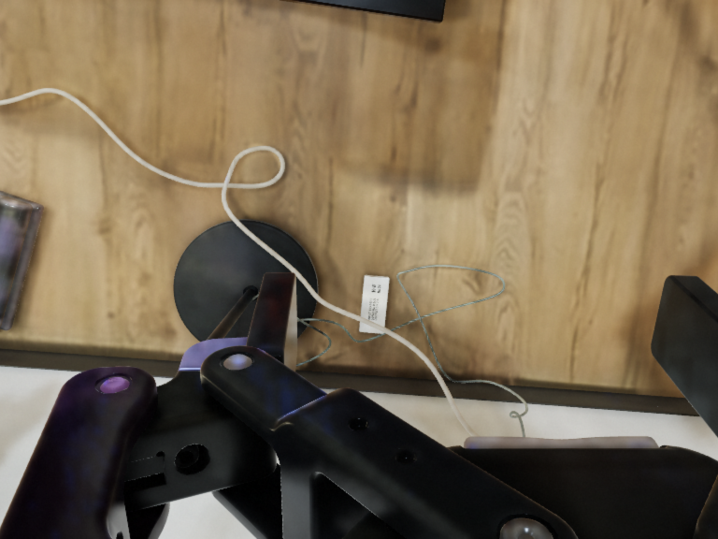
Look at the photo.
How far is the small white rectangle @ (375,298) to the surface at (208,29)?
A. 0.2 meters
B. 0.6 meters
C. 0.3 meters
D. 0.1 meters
B
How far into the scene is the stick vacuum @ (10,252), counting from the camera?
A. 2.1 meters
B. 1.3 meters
B
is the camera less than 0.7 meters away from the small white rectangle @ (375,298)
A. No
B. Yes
A
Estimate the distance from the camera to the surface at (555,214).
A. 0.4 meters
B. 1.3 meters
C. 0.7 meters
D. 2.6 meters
B
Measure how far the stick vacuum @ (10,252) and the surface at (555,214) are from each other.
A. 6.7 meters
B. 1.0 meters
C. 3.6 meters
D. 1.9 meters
B
